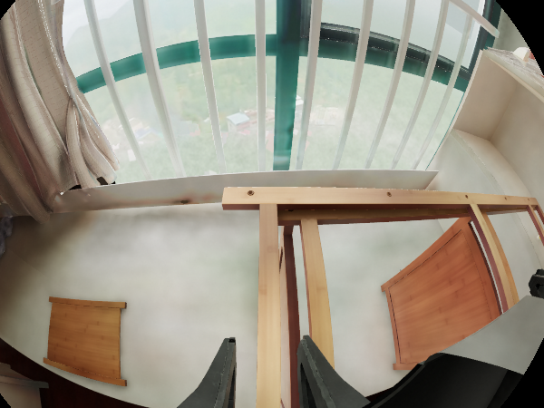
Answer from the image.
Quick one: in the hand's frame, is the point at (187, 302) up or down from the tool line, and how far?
It's 292 millimetres down.

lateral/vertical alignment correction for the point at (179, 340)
Left: 180 millimetres, down: 340 millimetres.

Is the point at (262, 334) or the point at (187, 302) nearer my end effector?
The point at (262, 334).

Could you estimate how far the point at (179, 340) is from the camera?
415 millimetres.

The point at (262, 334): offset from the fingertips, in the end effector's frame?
Left: 1 millimetre, down: 27 millimetres, forward: 26 millimetres.

